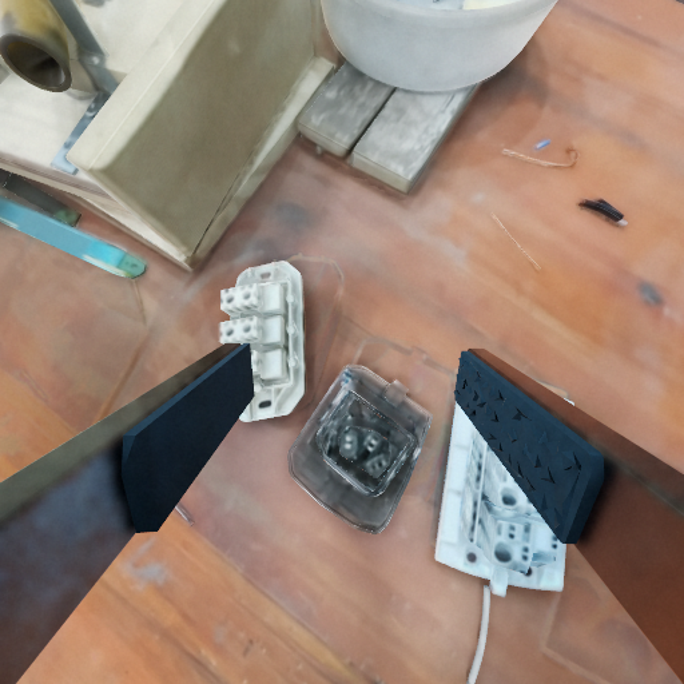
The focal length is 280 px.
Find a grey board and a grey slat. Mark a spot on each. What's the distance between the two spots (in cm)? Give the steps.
Grey board: pixel (422, 120), depth ≈ 20.5 cm
Grey slat: pixel (356, 116), depth ≈ 20.5 cm
Difference in the image plane ≈ 4.9 cm
Depth difference = 20.5 − 20.5 = 0.0 cm
Total distance = √(difference in the image plane² + depth difference²) = √(4.9² + 0.0²) = 4.9 cm
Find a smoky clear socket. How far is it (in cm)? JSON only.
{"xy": [339, 445], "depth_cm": 15.1}
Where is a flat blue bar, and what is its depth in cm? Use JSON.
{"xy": [27, 219], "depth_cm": 20.6}
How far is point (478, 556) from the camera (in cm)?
15.8
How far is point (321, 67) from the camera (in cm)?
21.8
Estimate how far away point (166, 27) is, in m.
0.123
